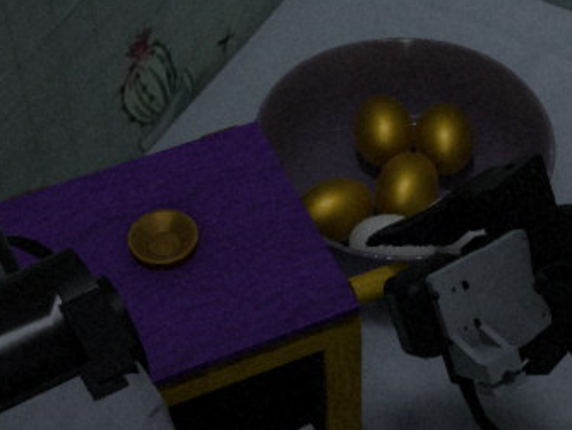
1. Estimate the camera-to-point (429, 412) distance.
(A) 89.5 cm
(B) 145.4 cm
A
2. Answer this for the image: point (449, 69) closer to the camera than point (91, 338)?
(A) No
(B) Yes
A
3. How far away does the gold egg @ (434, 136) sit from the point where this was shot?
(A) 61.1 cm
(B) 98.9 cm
B
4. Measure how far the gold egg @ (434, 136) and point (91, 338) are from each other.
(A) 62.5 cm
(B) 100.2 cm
A
